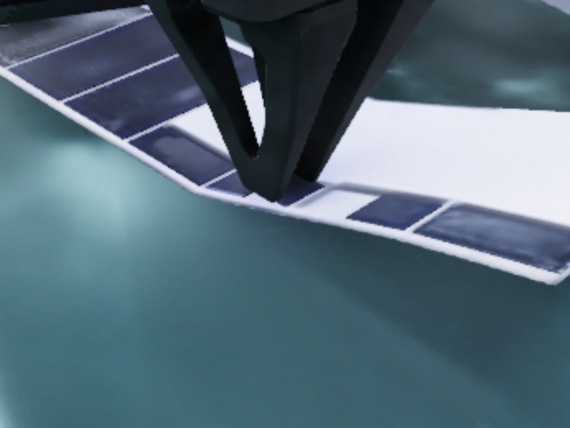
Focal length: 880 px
The Euclidean distance from the spot at (504, 124) to the white sheet @ (565, 208) measures 68 millimetres.
Judging by eye, the spot at (290, 45) is 203 millimetres from the camera.
Weighing the white sheet @ (565, 208) against the spot at (168, 84) for camera distance, the nearer is the white sheet @ (565, 208).
Seen from the camera, the spot at (504, 124) lies further off than the spot at (434, 229) by about 62 millimetres.
From where the picture was taken, the spot at (386, 116) is about 323 millimetres away.
The distance of the spot at (168, 84) from the spot at (379, 114) is about 87 millimetres.
The distance from the camera to the spot at (379, 114) comes out to 326 millimetres.
